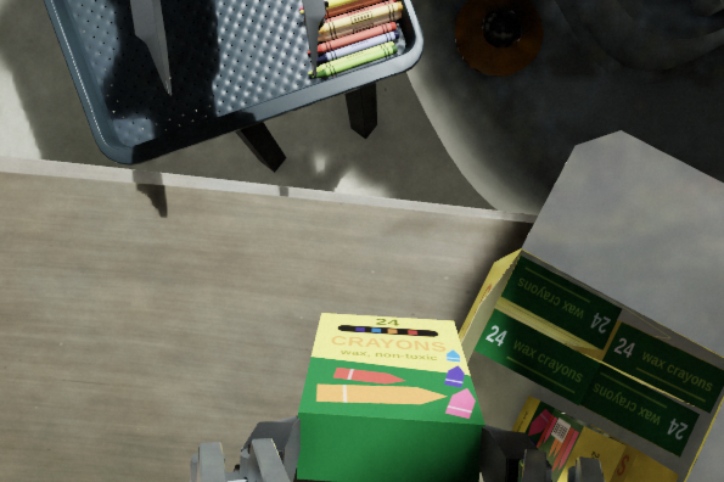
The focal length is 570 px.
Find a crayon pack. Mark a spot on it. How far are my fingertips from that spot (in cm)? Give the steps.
Where the fingertips would meet: pixel (387, 424), depth: about 22.9 cm
Crayon pack: pixel (389, 414), depth: about 20.9 cm
Forward = object depth - fingertip depth = 20.9 - 22.9 = -2.0 cm
Right of the fingertips: about 0.0 cm
Down from the fingertips: about -1.0 cm
Straight-line distance = sqrt(forward^2 + right^2 + down^2) = sqrt((-2.0)^2 + 0.0^2 + (-1.0)^2) = 2.2 cm
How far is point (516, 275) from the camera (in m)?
0.340
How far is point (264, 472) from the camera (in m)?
0.129
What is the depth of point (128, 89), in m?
0.524
